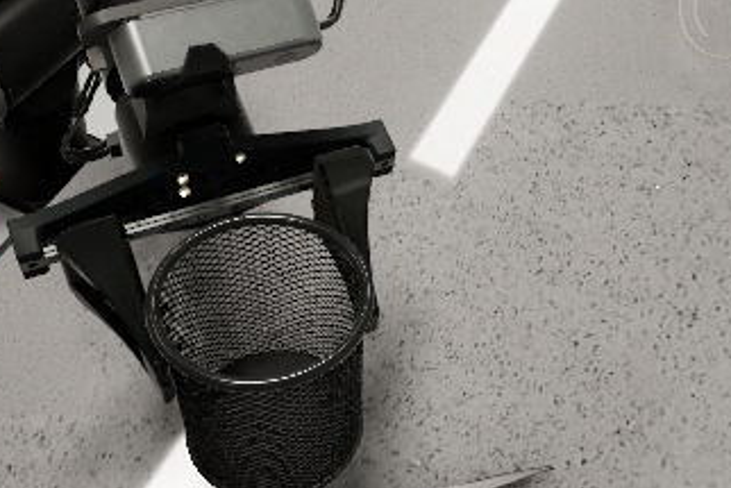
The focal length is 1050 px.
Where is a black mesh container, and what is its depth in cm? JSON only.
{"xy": [257, 452], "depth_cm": 43.6}
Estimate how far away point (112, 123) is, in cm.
173.6
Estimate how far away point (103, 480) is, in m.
0.522
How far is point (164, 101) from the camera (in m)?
0.446
